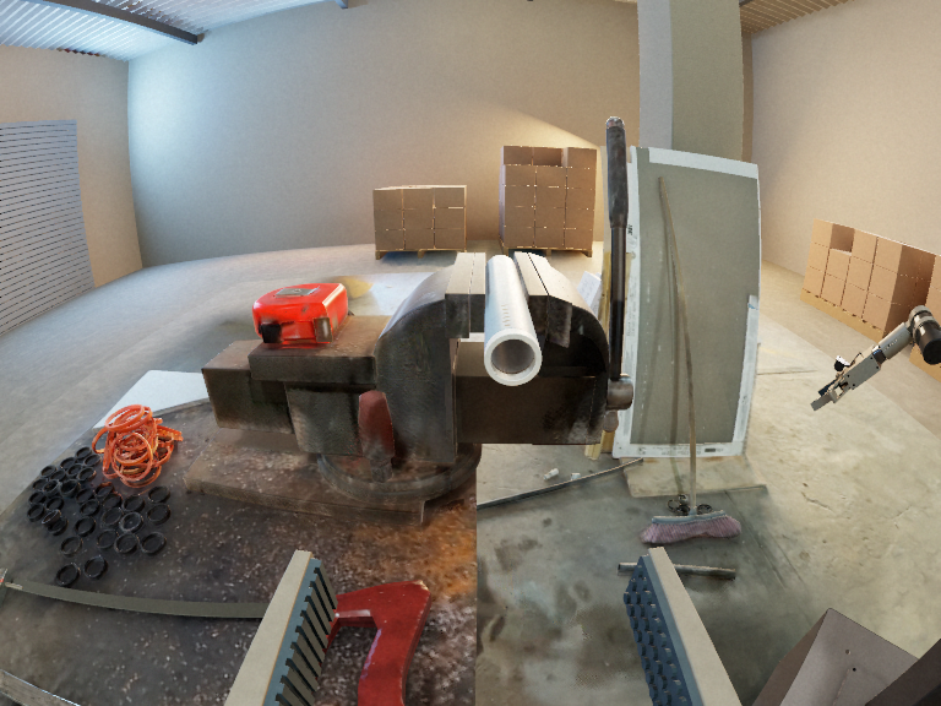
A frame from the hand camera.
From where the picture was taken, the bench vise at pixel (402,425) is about 12.9 in away.
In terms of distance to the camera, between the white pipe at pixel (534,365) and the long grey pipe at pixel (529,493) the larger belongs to the long grey pipe.
